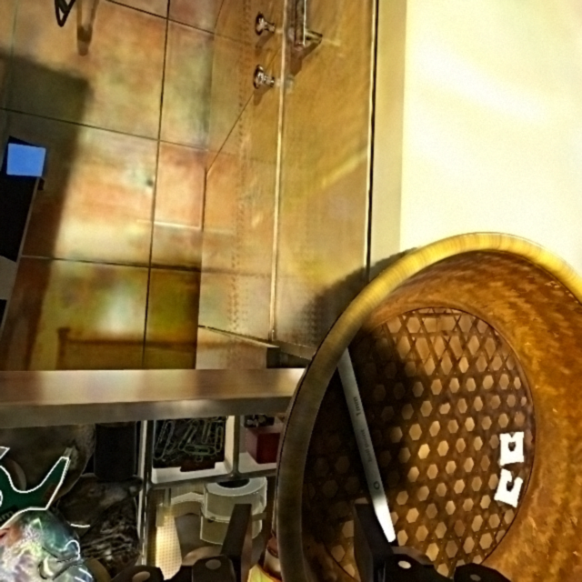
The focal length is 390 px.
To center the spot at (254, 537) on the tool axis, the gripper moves 38 mm left and 115 mm down.
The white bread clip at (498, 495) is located 177 mm from the end effector's fingertips.
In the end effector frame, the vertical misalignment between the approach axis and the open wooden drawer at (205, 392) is 28 mm up.
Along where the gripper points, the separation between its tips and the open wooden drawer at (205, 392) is 138 mm.
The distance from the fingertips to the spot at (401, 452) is 102 mm.
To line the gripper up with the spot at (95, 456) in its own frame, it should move 169 mm left and 33 mm down.
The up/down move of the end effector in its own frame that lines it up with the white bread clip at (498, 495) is 35 mm down.
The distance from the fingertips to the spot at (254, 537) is 238 mm.
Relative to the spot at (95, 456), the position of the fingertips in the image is lower.
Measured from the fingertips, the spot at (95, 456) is 245 mm away.
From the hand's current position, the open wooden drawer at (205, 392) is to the left.
